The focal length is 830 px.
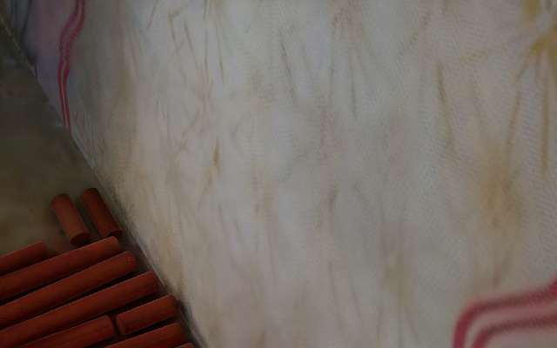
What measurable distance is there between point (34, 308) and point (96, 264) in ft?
0.29

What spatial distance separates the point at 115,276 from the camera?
96.9cm

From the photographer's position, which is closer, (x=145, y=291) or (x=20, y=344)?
(x=20, y=344)

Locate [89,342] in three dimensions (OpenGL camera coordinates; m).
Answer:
(-0.206, -0.183, -0.907)

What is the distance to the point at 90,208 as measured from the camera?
3.333 ft

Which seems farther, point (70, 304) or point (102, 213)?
point (102, 213)

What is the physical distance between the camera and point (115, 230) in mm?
999

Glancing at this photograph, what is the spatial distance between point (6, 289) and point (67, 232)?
0.10 meters

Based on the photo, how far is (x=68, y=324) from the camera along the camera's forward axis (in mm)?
913

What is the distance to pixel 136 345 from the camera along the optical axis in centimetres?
90.9

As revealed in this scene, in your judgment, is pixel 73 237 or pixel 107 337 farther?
pixel 73 237

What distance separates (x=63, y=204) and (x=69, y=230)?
0.04m

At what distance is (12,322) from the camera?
89.8 centimetres

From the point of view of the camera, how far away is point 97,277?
0.95 meters

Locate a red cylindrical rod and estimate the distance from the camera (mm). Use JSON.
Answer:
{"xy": [82, 286], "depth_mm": 943}

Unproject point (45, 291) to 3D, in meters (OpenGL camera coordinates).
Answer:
(-0.258, -0.130, -0.923)

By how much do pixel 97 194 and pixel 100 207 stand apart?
0.069 ft

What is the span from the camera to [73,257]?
0.96m
